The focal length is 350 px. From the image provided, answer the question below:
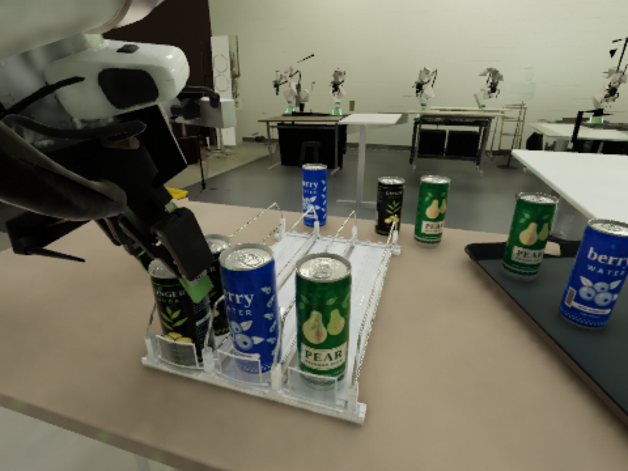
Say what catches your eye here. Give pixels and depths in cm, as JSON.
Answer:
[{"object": "white can dispenser rack", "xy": [314, 399], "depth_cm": 32.4}, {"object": "green soda can", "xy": [317, 305], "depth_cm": 29.8}, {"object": "blue water can", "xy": [619, 246], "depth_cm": 38.8}]

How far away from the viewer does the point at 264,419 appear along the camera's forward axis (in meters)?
0.328

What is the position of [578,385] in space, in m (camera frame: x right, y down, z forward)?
(0.278, 0.157, 0.361)

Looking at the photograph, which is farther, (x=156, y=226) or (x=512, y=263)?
(x=512, y=263)

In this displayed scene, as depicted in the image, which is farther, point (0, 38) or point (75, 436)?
point (75, 436)

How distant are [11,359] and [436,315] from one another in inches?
20.53

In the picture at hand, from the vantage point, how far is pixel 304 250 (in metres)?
0.635

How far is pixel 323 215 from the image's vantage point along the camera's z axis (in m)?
0.746

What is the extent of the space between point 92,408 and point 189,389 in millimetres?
90

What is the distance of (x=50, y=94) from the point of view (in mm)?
202

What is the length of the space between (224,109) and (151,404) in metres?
0.292

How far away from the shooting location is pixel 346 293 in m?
0.303

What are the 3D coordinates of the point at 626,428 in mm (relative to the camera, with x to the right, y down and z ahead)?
(286, 177, 316)

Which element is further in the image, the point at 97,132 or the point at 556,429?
the point at 556,429

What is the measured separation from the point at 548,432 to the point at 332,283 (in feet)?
0.793

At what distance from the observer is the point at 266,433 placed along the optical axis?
0.315m

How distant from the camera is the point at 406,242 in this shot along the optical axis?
0.687 m

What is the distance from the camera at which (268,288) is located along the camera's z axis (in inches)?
12.85
